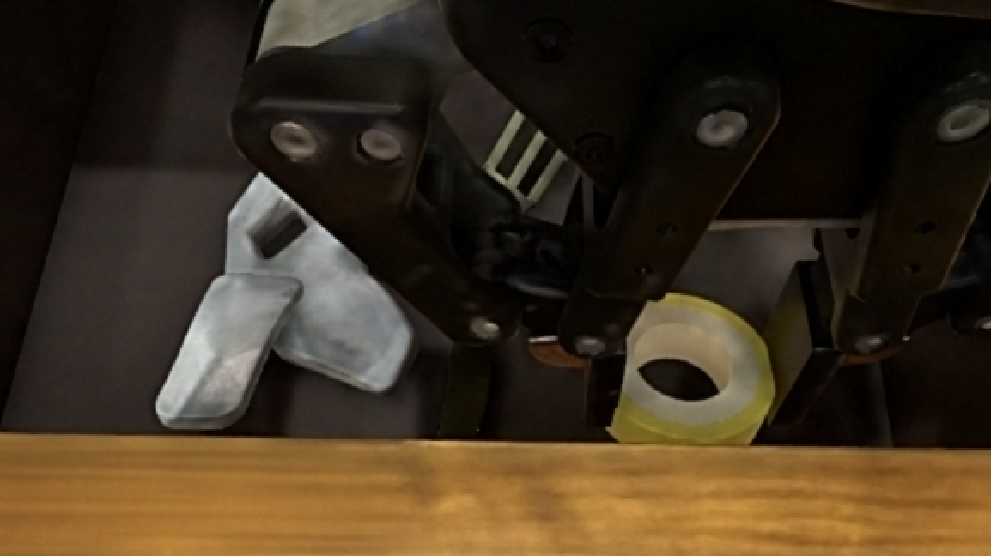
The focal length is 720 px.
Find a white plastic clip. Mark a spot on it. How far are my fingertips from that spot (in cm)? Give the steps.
Where the fingertips would meet: pixel (686, 382), depth ~ 17.3 cm
White plastic clip: pixel (363, 349), depth ~ 20.5 cm
Forward = object depth - fingertip depth = 20.5 - 17.3 = 3.2 cm
Right of the fingertips ~ -8.7 cm
Down from the fingertips ~ -0.9 cm
Total distance = sqrt(forward**2 + right**2 + down**2) = sqrt(3.2**2 + (-8.7)**2 + (-0.9)**2) = 9.3 cm
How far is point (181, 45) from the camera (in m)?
0.253
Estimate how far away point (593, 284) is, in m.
0.103
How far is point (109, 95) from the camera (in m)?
0.244
